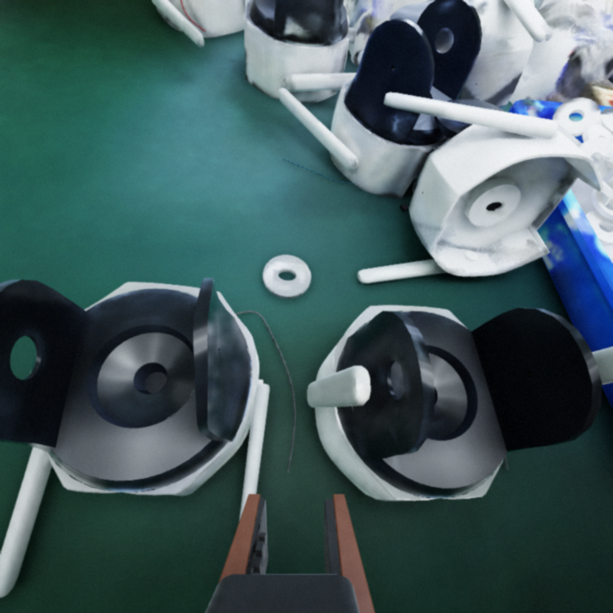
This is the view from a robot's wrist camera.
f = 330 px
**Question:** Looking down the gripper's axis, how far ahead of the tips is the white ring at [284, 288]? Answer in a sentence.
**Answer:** Ignoring sideways offset, the white ring at [284, 288] is ahead of the fingertips along the approach axis by 17.8 cm.

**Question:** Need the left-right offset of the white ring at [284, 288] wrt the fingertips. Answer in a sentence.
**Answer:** The left/right displacement of the white ring at [284, 288] relative to the tool tip is 1.5 cm to the left.

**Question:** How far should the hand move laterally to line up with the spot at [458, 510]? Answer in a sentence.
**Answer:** The TCP must translate sideways to align with the spot at [458, 510], by 11.2 cm to the right.

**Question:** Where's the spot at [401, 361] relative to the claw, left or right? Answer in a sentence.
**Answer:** To bring the tool in line with the spot at [401, 361], nudge it right.

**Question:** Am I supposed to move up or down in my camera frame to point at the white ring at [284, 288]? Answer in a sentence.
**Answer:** In the camera picture, the jaws need to travel toward the white ring at [284, 288] by going up.

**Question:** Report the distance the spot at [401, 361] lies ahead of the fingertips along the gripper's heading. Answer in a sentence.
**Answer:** Projected onto the approach axis, the distance from the fingertips to the spot at [401, 361] comes to 3.0 cm.

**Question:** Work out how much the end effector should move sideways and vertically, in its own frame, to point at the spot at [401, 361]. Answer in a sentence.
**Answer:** To center the spot at [401, 361] on the tool axis, the gripper moves 4.5 cm to the right and 5.4 cm up.

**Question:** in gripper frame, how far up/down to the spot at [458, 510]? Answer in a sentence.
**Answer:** The up/down move of the end effector in its own frame that lines it up with the spot at [458, 510] is 8.2 cm down.

